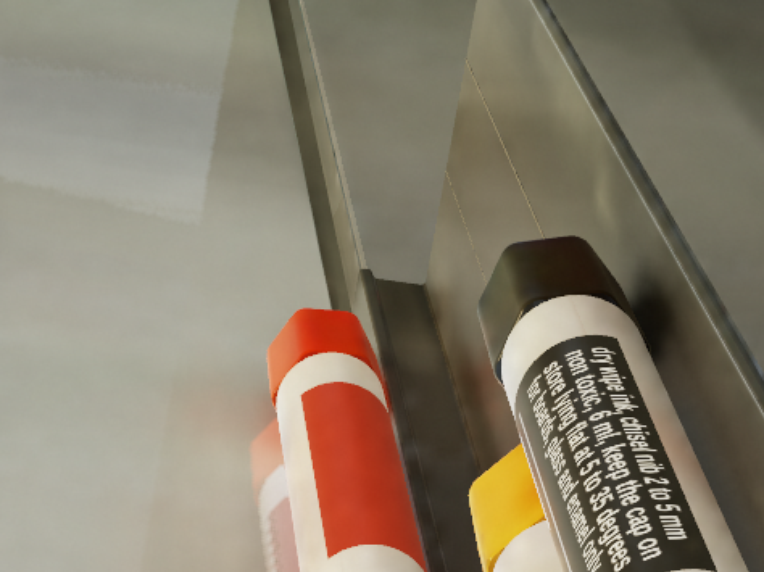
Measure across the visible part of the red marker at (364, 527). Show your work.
Actual size ≈ 1.7 cm
Edges: (295, 539), (413, 519)
Apparent size = √((413 − 295)² + (539 − 519)²) = 120 px
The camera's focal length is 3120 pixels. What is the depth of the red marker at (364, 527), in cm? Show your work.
Depth = focal length × actual size / apparent size = 3120 × 1.7 / 120 = 44.2 cm
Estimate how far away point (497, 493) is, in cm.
35.7
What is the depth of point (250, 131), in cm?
67.1
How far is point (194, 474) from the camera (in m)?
0.47
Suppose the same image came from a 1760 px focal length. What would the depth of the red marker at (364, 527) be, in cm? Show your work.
Depth = focal length × actual size / apparent size = 1760 × 1.7 / 120 = 24.9 cm
